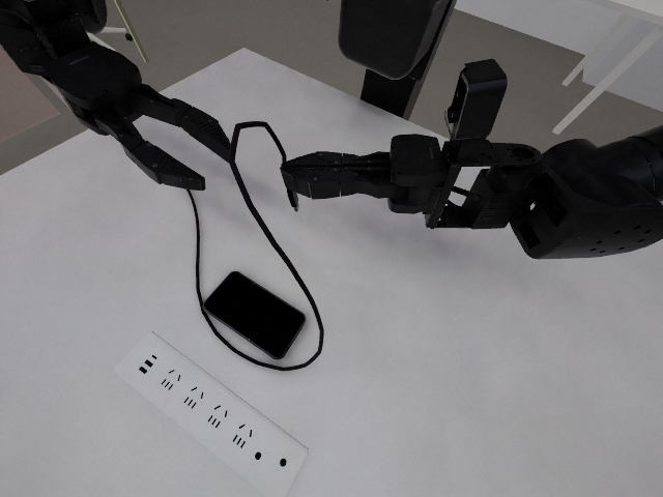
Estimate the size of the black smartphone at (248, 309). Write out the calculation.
Real span ≈ 15.3 cm
Edges: (216, 288), (295, 340)
Apparent span = √((295 − 216)² + (340 − 288)²) = 95 px
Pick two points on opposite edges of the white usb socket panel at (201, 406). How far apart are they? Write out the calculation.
Real span ≈ 28.6 cm
Edges: (129, 351), (295, 479)
Apparent span = √((295 − 129)² + (479 − 351)²) = 210 px
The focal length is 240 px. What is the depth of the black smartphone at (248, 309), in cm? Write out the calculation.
Depth = focal length × real span / apparent span = 240 × 15.3 / 95 = 38.7 cm
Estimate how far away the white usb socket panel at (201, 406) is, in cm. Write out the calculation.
Depth = focal length × real span / apparent span = 240 × 28.6 / 210 = 32.7 cm
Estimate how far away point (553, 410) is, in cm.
37.5
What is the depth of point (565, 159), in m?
0.269
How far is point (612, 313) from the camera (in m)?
0.465
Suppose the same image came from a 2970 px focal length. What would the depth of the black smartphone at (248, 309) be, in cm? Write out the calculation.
Depth = focal length × real span / apparent span = 2970 × 15.3 / 95 = 478.3 cm
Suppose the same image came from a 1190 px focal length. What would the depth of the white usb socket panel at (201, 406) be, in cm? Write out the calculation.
Depth = focal length × real span / apparent span = 1190 × 28.6 / 210 = 162.1 cm
